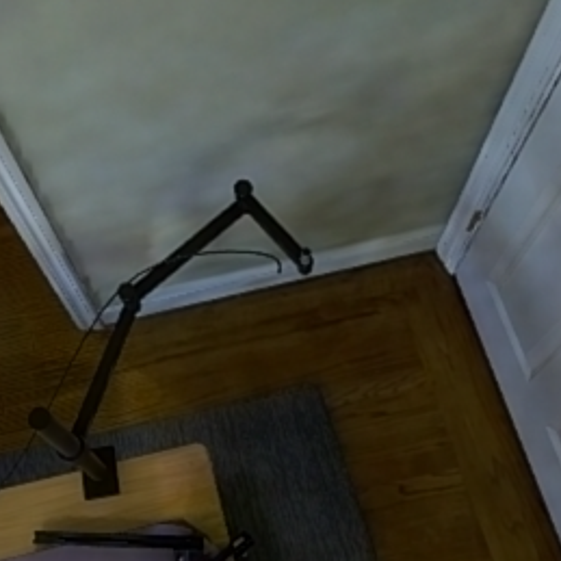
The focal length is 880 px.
Give the depth of the spot at pixel (549, 87) relative to the camera. A rough figure will do. Reply in plain English.
Somewhere near 1.6m.
Can you tell if the spot at pixel (484, 196) is closer to the camera than the spot at pixel (494, 11)? (yes/no)
No.
When you look at this picture and think about how far things are from the camera, which would you say is nearer, the spot at pixel (206, 559) or the spot at pixel (505, 551)? Reply in plain English.
Going with the spot at pixel (206, 559).
What's the depth to the spot at pixel (538, 35)? A rough figure will do. Reply in plain English.
About 1.6m.
So how far away from us is the spot at pixel (384, 501) in this picture? A rough figure will do. Reply in plain English.
It's roughly 2.3m from the lens.
Calculate the distance from the spot at pixel (484, 196) to the spot at pixel (384, 501). A rough figure will do. Reply in plain English.
The distance is about 0.8m.
Checking: how far is the spot at pixel (549, 87) from the spot at pixel (494, 11)? A rough figure will do. Reply in plain English.
About 0.2m.
